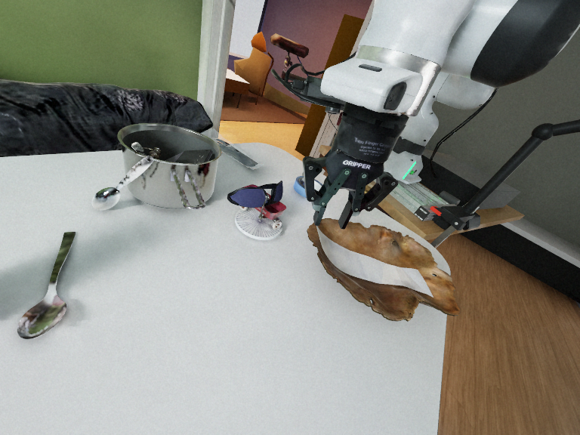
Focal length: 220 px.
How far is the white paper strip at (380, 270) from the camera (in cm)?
41.4
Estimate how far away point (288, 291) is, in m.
0.360
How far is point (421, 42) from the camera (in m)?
0.192
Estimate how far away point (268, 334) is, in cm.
29.5
